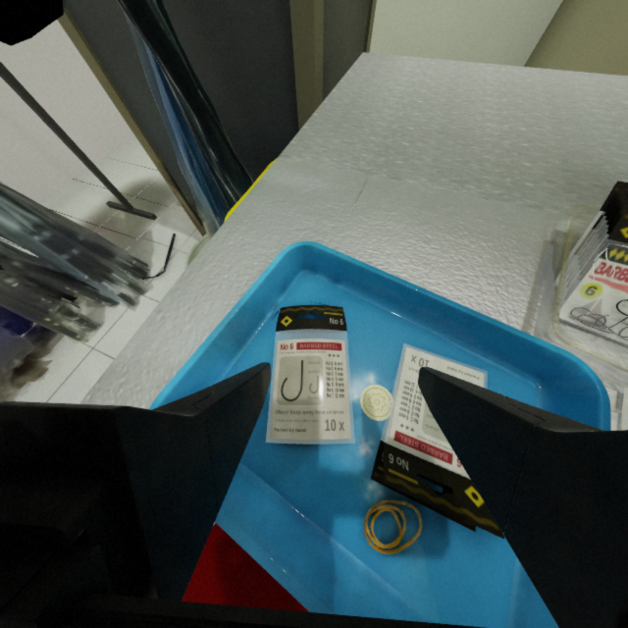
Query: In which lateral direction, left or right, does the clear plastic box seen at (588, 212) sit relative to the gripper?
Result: right
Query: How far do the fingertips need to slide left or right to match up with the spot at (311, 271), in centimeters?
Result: left: 2.5 centimeters
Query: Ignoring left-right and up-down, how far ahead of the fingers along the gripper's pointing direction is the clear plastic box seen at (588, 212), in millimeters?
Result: 162 millimeters
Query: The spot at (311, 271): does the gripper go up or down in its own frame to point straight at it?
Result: up
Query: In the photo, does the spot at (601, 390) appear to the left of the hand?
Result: no
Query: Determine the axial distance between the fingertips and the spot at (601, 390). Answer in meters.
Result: 0.039 meters
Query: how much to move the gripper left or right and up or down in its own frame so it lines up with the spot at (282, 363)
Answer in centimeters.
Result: left: 4.7 centimeters, down: 2.7 centimeters
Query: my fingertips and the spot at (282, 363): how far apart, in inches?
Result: 3.3 inches
